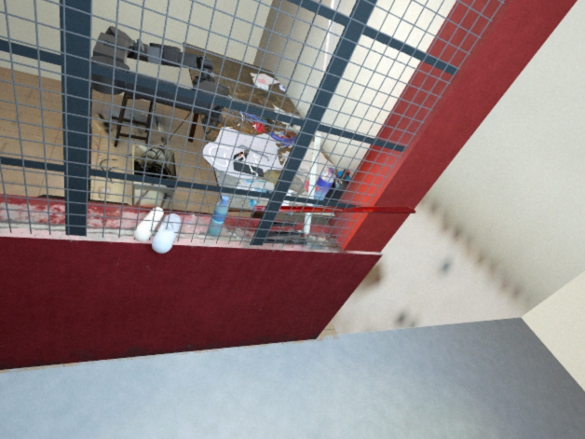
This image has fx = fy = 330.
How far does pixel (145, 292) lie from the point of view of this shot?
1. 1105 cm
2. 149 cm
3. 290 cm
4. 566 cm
2. 149 cm
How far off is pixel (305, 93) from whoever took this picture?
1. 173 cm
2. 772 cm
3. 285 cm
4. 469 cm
3. 285 cm
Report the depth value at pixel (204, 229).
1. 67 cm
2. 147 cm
2. 147 cm
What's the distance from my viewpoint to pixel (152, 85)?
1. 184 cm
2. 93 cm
2. 93 cm
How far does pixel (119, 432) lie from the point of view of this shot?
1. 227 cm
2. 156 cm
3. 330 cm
2. 156 cm
